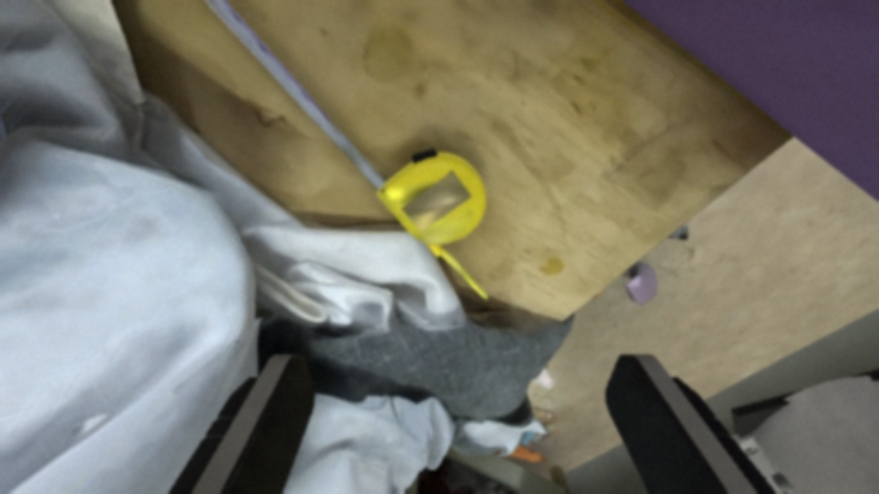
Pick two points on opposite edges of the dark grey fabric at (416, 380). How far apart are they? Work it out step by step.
Real size ~ 11.6 cm
Endpoints: (416, 321), (416, 476)
Size in pixels = 476 - 321 = 155 px
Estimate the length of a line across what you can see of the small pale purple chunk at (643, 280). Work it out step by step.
Real size ~ 11.5 cm
Endpoints: (628, 293), (654, 272)
Size in pixels = sqrt((654 - 628)**2 + (293 - 272)**2) = 33 px
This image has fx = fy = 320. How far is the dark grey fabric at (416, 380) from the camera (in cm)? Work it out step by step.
Distance from the camera = focal length * real size / size in pixels = 320 * 11.6 / 155 = 23.9 cm
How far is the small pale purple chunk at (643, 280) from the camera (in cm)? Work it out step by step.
Distance from the camera = focal length * real size / size in pixels = 320 * 11.5 / 33 = 111.5 cm
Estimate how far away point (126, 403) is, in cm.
10.5
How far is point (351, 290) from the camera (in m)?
0.230
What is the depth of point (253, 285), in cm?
15.3
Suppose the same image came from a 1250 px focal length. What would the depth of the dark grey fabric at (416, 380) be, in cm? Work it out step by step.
Distance from the camera = focal length * real size / size in pixels = 1250 * 11.6 / 155 = 93.5 cm
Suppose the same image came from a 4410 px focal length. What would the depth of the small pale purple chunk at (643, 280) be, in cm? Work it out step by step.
Distance from the camera = focal length * real size / size in pixels = 4410 * 11.5 / 33 = 1536.8 cm
